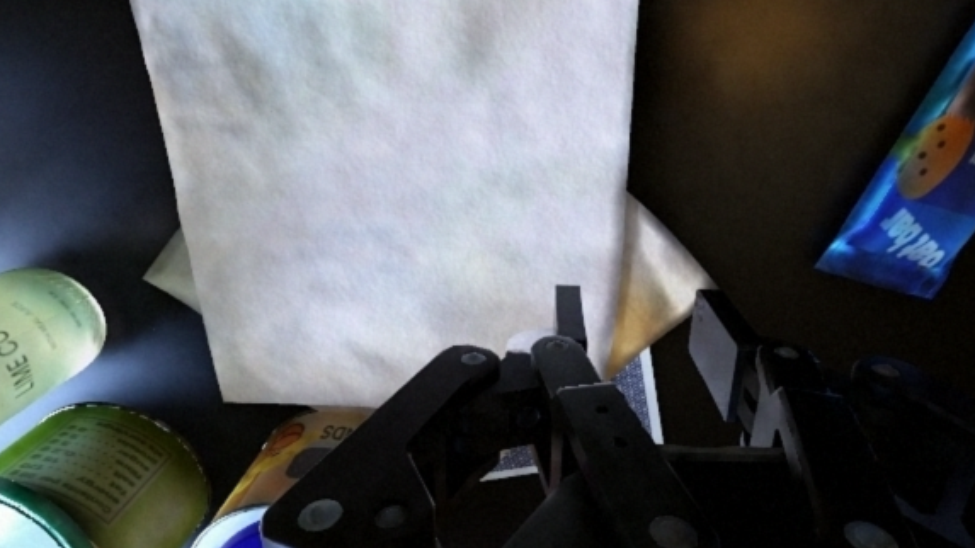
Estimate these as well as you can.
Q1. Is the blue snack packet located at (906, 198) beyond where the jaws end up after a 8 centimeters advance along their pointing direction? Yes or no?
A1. No.

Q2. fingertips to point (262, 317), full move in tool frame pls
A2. Left 14.0 centimeters, down 2.5 centimeters, forward 4.7 centimeters.

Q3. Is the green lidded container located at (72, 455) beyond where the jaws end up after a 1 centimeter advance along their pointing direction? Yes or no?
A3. Yes.

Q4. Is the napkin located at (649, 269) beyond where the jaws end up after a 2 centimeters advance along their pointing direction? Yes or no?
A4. Yes.

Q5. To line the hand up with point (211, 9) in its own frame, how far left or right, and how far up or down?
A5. Left 14.0 centimeters, up 8.9 centimeters.

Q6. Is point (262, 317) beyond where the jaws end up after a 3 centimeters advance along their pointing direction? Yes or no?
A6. Yes.

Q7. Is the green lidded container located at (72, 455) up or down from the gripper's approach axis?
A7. Down.

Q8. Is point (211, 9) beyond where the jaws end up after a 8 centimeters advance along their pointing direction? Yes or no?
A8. No.

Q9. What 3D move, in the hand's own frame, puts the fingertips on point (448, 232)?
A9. Left 6.4 centimeters, up 1.1 centimeters, forward 4.8 centimeters.

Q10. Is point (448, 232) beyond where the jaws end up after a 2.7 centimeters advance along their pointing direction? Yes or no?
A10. Yes.

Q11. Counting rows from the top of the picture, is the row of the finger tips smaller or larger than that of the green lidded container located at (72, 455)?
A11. Smaller.

